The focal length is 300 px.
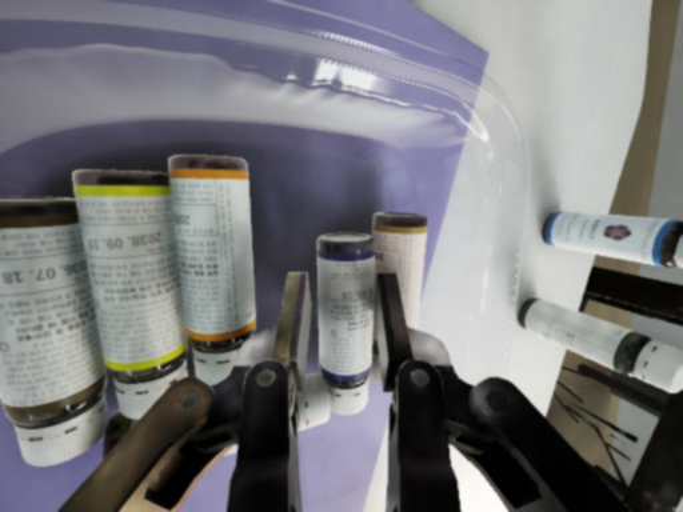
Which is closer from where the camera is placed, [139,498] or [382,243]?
[139,498]

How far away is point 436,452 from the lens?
0.068 m

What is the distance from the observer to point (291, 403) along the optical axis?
0.091 meters

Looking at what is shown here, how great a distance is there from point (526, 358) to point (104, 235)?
262 millimetres

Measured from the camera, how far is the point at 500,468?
85mm

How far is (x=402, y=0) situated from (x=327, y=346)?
0.148 m

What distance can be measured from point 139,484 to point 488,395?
8.3cm

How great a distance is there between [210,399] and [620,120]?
0.294m

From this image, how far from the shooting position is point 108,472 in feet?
0.215

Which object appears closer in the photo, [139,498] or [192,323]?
[139,498]

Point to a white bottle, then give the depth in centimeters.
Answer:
[342,331], 12.2 centimeters

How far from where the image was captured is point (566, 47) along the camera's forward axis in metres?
0.174

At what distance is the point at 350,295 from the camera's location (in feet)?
0.387

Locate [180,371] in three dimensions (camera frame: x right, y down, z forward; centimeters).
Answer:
(-5.5, 4.0, 10.4)

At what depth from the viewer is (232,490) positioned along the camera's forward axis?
0.060 metres

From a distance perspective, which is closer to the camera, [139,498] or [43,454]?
[139,498]

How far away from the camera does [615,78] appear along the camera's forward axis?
0.649 ft

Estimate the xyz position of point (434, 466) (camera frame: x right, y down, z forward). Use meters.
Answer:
(0.020, 0.045, 0.065)
